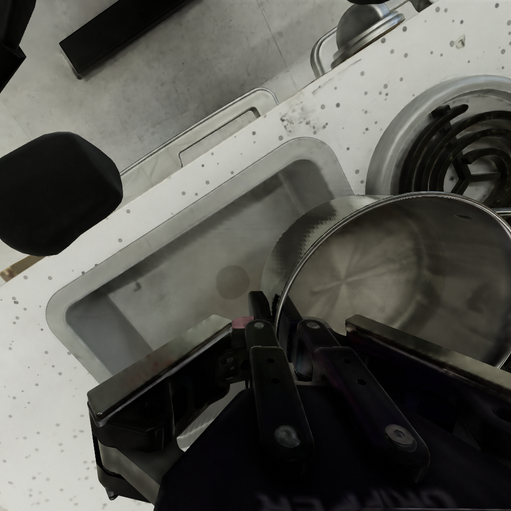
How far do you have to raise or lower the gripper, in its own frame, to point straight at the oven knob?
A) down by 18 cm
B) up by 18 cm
B)
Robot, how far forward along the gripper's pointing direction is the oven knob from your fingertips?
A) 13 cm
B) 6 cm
A)
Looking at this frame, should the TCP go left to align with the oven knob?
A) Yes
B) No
B)
